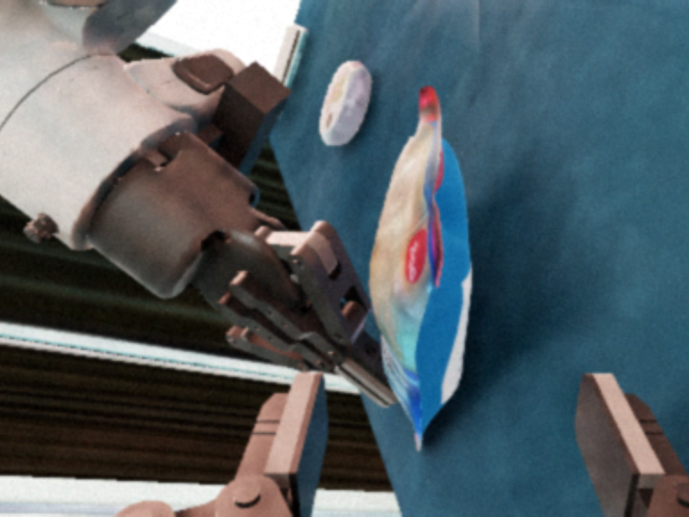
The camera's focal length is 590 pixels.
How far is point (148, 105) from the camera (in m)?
0.273
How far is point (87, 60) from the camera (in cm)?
26.6
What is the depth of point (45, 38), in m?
0.264
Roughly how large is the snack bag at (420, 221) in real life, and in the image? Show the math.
Real size ≈ 16.9 cm
Edges: (420, 88), (420, 444)
Size in the image = 444 - 88 = 356 px
